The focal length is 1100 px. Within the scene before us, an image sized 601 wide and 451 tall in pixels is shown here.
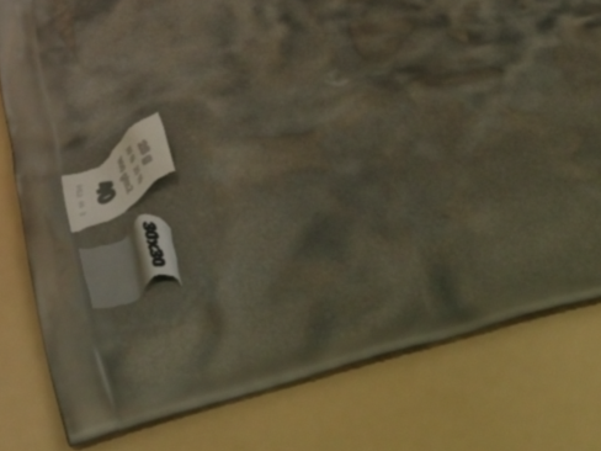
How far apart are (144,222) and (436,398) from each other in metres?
0.142

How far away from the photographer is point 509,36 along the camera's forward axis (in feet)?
1.693

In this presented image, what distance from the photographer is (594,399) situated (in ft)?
1.314

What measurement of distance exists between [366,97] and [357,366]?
137 mm

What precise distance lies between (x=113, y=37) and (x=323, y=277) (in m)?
0.182

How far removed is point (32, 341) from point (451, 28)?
9.51 inches

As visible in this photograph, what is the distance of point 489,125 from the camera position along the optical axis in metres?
0.486

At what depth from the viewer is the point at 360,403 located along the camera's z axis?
41.0 cm

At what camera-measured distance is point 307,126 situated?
1.626 feet

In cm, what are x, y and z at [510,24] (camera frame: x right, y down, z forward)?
(10.0, -9.6, 52.2)

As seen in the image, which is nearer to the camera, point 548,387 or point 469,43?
point 548,387

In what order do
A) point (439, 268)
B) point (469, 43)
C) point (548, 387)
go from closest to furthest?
point (548, 387) → point (439, 268) → point (469, 43)

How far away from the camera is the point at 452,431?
15.71 inches

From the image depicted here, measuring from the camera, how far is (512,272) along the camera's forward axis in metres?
0.432

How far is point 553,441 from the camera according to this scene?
15.44 inches

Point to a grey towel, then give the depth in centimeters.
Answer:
(504,116), 48.8 centimeters

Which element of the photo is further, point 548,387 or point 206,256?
point 206,256

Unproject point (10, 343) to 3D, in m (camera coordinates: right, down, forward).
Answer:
(-0.116, 0.047, 0.445)
